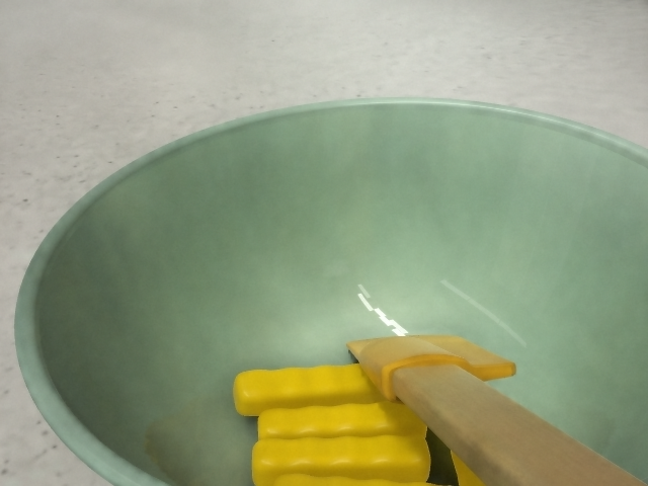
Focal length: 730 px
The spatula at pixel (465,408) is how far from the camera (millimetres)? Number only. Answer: 133
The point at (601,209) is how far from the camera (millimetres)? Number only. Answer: 211
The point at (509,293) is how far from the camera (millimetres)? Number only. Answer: 236
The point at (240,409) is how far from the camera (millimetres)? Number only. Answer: 216
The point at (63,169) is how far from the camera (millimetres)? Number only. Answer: 407
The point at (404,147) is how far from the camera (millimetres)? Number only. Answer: 242
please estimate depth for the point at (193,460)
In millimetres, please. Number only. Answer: 199
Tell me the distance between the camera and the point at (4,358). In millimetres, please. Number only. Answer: 276
